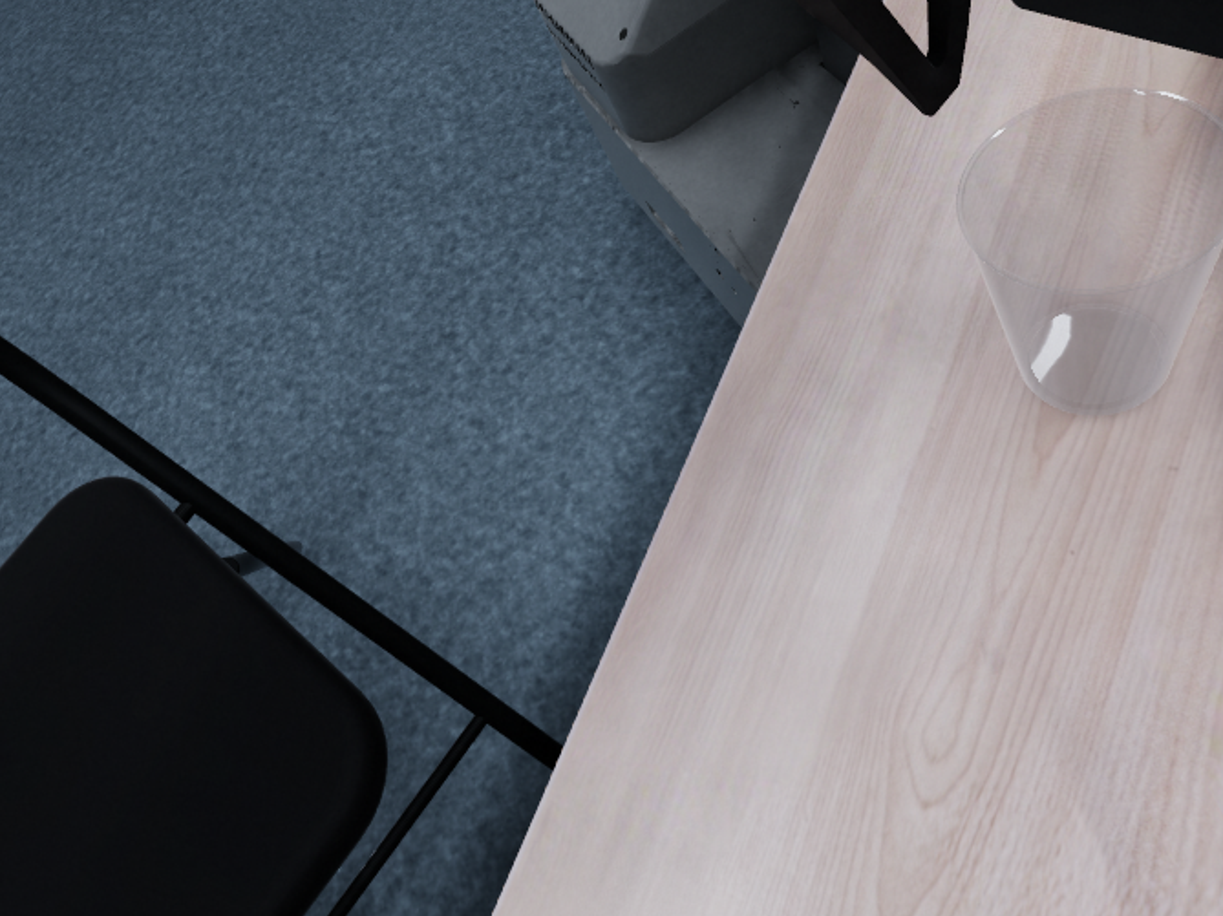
Check whether the width of the clear cup located at (1084, 308) is under 0.051 metres. -> No.
Could you estimate how far the clear cup located at (1084, 308) is from the camera? -> About 0.28 metres.
